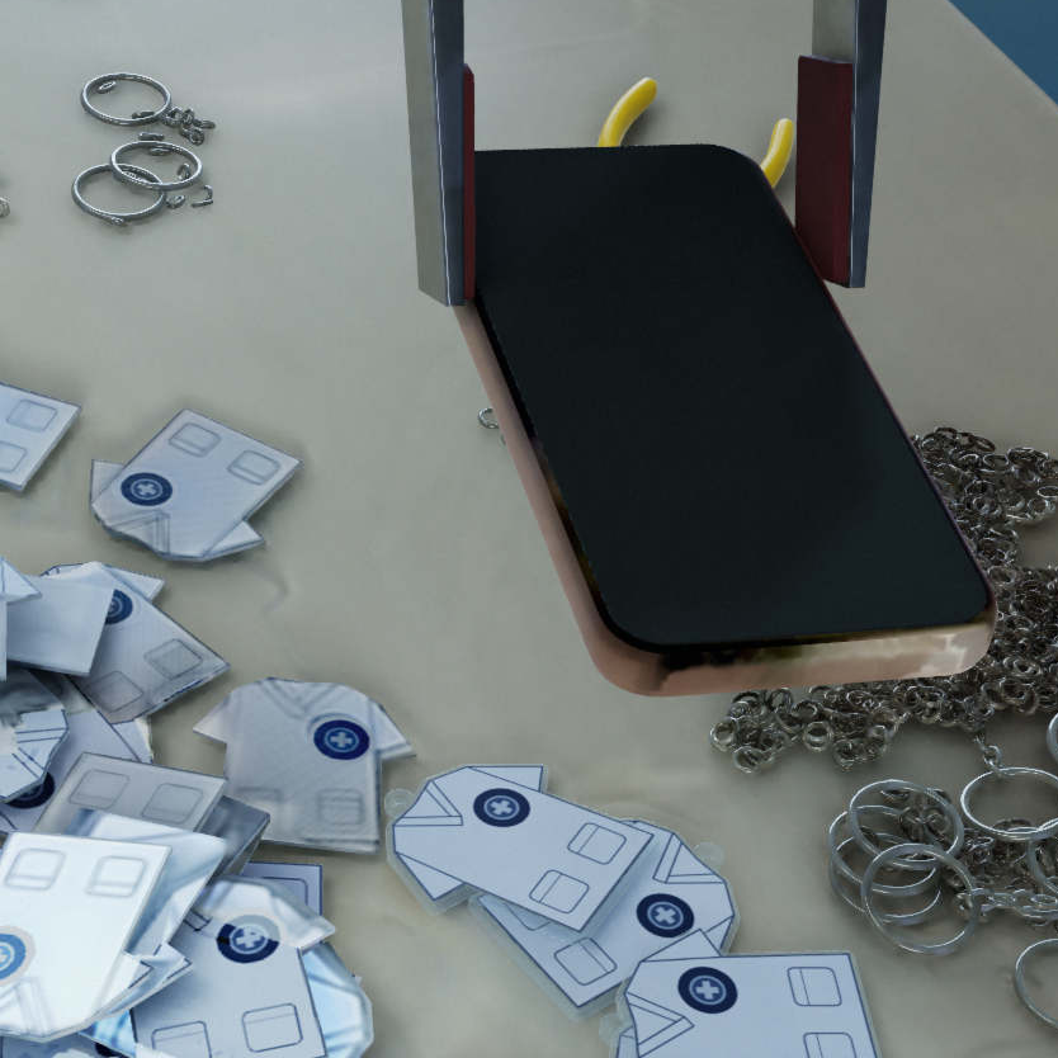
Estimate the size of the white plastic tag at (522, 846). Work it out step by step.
Actual span ≈ 5.4 cm
Edges: (392, 819), (639, 872)
Apparent span = √((639 - 392)² + (872 - 819)²) = 253 px
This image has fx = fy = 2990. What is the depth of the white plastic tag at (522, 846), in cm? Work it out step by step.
Distance = focal length · actual span / apparent span = 2990 · 5.4 / 253 = 63.8 cm
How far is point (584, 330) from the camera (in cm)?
56.1
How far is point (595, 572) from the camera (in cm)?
50.8
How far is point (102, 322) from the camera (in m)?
0.772
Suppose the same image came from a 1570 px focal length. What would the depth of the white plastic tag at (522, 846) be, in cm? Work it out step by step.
Distance = focal length · actual span / apparent span = 1570 · 5.4 / 253 = 33.5 cm
